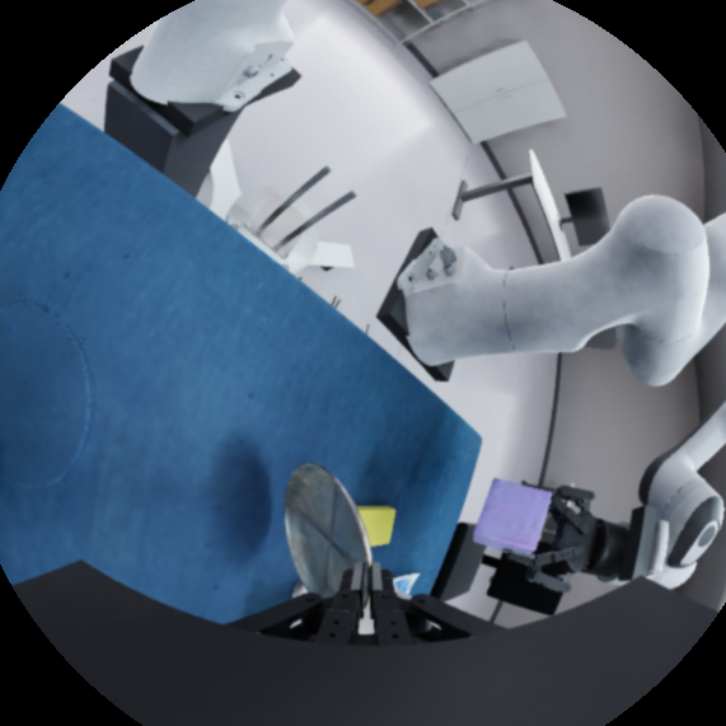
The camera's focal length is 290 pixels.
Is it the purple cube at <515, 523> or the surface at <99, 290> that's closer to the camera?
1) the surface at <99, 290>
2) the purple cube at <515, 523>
1) the surface at <99, 290>
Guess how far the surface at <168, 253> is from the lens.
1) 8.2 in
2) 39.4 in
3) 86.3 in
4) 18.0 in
1) 8.2 in
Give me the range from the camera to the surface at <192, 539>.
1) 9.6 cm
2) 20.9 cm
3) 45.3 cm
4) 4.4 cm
2) 20.9 cm
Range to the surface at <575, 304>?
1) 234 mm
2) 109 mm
1) 234 mm
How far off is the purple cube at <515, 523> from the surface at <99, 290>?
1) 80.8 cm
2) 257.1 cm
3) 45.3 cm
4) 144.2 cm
3) 45.3 cm
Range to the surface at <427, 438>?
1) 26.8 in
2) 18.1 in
2) 18.1 in
